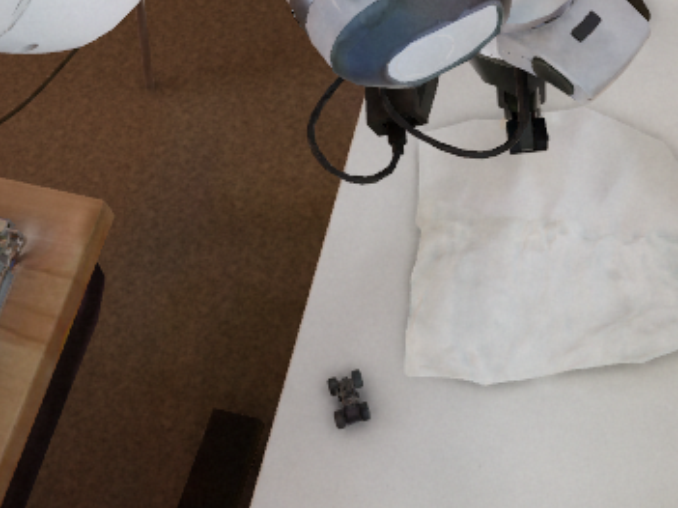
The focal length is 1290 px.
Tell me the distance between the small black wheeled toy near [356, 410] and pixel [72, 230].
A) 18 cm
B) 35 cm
B
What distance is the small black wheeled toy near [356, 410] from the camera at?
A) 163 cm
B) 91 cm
B
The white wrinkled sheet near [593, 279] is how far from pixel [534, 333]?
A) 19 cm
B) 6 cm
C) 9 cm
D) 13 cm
B
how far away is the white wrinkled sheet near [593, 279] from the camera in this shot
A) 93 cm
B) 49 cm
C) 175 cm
A
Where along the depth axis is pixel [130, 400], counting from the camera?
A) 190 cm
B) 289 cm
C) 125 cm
A
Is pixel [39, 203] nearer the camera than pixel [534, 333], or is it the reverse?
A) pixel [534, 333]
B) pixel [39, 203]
A
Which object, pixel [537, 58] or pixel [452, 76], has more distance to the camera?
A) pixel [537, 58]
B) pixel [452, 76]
B
